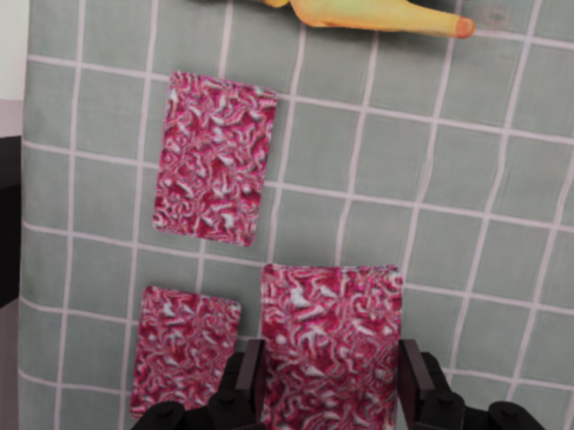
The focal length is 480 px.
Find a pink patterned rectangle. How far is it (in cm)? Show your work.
Position in the image: (218, 179)
Opposite edges: (198, 237), (224, 80)
Size in pixels = √((224 − 198)² + (237 − 80)²) = 159 px
Physical size ≈ 8.6 cm
Depth = focal length × physical size / size in pixels = 480 × 8.6 / 159 = 26.0 cm
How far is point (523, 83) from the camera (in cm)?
25.2
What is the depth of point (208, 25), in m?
0.249
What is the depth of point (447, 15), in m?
0.213
